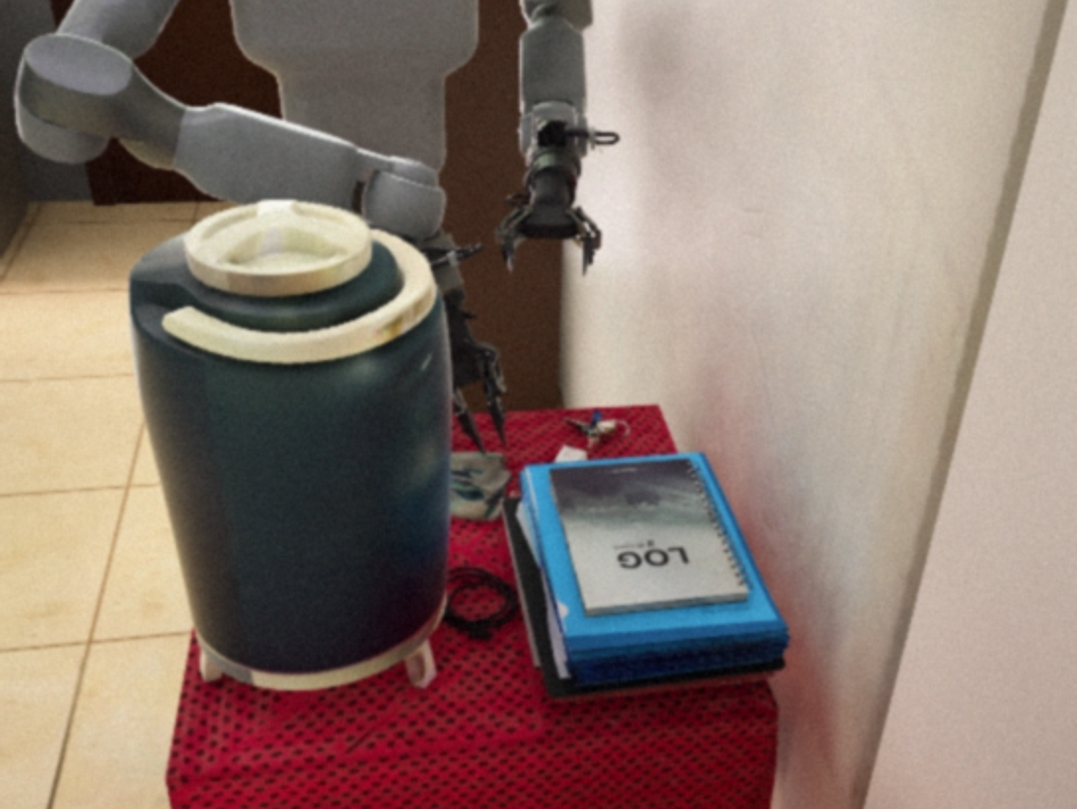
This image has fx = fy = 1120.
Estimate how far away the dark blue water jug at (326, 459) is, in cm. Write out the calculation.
True span: about 24.6 cm
Edges: (156, 461), (450, 458)
Apparent span = sqrt((450 - 156)^2 + (461 - 458)^2) = 294 px
Distance = focal length * true span / apparent span = 1120 * 24.6 / 294 = 93.7 cm
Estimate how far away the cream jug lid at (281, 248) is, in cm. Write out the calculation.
True span: about 14.4 cm
Edges: (184, 248), (371, 248)
Apparent span = 371 - 184 = 187 px
Distance = focal length * true span / apparent span = 1120 * 14.4 / 187 = 86.2 cm
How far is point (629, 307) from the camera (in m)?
1.99
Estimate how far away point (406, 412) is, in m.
0.92
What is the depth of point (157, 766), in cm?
192.2
